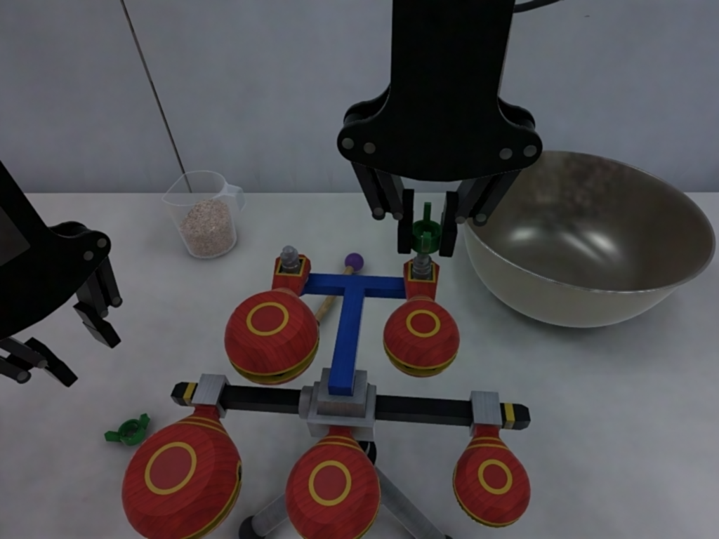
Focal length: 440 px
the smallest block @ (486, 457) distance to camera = 21 centimeters.
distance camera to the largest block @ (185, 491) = 20 centimeters.
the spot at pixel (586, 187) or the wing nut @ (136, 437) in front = The wing nut @ (136, 437).
